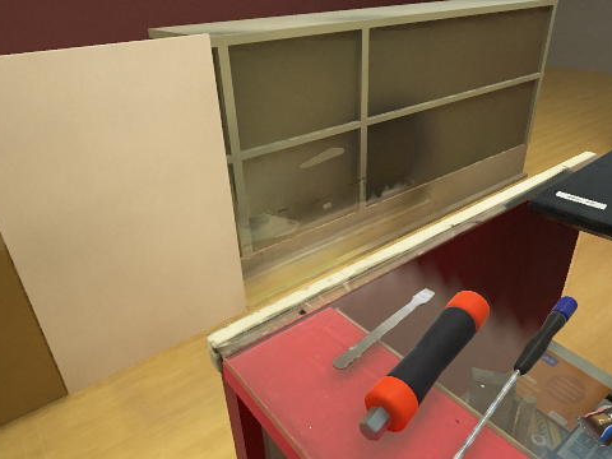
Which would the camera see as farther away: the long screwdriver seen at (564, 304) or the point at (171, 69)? Given the long screwdriver seen at (564, 304) and the point at (171, 69), the farther one from the lens is the point at (171, 69).
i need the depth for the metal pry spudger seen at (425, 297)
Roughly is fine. The range from the camera to the metal pry spudger seen at (425, 297) is 0.4 metres.
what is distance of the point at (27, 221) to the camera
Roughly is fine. The estimated depth of the point at (27, 221) from the camera is 1.2 metres.
